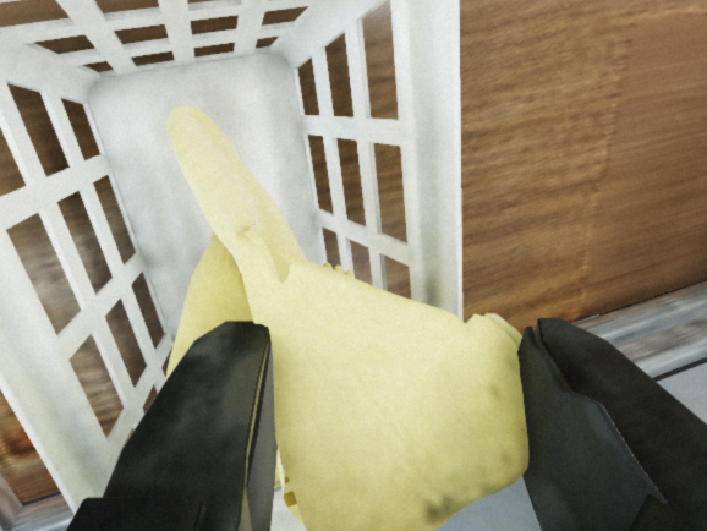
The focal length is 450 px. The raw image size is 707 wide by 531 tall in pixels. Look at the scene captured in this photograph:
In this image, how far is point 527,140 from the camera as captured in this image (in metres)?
0.18

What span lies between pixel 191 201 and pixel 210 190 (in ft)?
0.23

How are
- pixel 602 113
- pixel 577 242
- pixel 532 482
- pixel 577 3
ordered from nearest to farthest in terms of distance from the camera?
pixel 532 482
pixel 577 3
pixel 602 113
pixel 577 242

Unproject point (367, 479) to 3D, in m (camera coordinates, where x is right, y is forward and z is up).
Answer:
(0.002, 0.070, -0.034)

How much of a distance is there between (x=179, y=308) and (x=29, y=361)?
0.06 metres

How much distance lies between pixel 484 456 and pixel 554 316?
164mm

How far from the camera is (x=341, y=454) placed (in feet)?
0.23

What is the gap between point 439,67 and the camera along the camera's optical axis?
0.307ft

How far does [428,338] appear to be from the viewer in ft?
0.24

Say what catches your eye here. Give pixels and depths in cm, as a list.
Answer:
- white basket [39, 384]: 9.3 cm
- yellow cloth [362, 422]: 7.0 cm

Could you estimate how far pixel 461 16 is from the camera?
15.2cm

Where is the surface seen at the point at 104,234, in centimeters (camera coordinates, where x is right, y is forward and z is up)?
(-6.9, 12.1, 0.8)

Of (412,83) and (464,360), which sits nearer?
(464,360)

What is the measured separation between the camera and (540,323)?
0.08 metres

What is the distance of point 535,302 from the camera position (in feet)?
0.69

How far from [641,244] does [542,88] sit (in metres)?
0.10

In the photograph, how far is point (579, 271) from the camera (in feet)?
0.70

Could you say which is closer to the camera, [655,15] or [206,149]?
[206,149]
